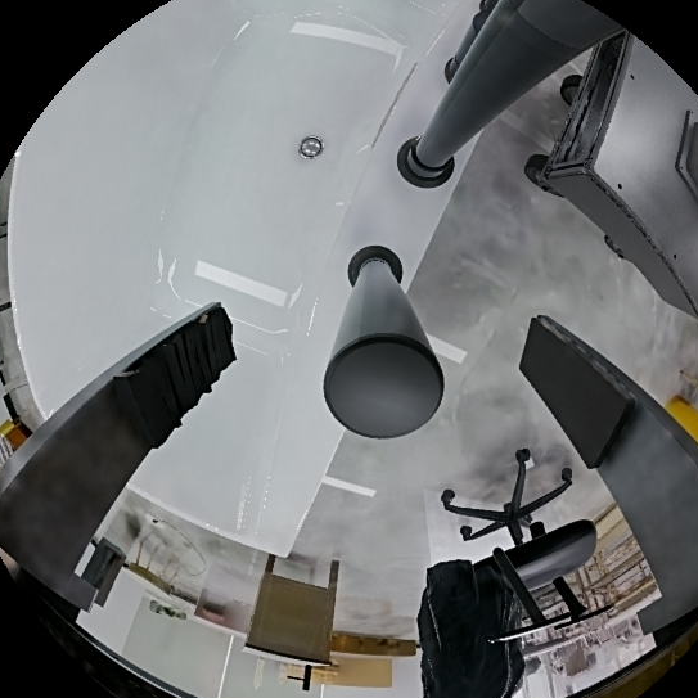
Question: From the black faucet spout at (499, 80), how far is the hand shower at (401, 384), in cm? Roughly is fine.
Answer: About 9 centimetres.

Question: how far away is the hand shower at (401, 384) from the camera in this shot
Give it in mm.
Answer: About 65 millimetres.

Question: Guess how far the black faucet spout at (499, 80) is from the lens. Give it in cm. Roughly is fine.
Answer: About 5 centimetres.

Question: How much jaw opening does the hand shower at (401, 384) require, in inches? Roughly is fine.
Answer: About 1 inch.

